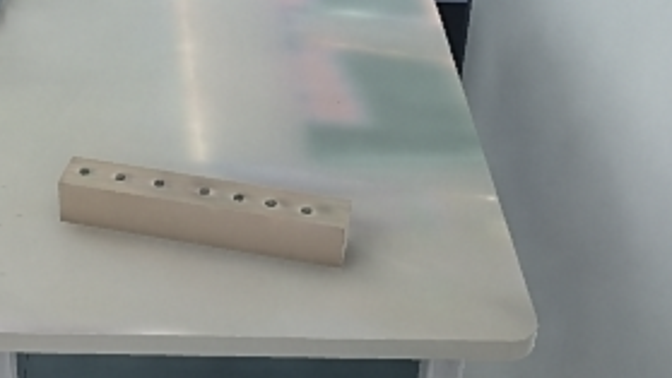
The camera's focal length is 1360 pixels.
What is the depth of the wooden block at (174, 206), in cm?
89.9
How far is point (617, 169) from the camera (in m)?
1.250
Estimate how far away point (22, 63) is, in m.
1.111
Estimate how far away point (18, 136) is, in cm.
102.1
